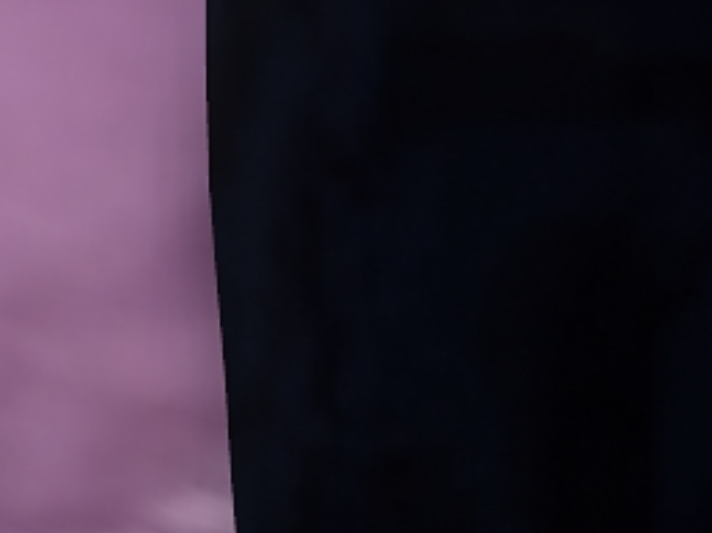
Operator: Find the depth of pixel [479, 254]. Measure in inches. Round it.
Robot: 4
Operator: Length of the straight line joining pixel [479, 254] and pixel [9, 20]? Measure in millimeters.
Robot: 68
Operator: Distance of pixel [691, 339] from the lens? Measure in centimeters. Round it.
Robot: 11
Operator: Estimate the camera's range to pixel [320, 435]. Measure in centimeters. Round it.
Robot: 10
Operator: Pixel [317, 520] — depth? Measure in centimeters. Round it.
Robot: 11
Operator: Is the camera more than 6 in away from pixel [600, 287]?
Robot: nope
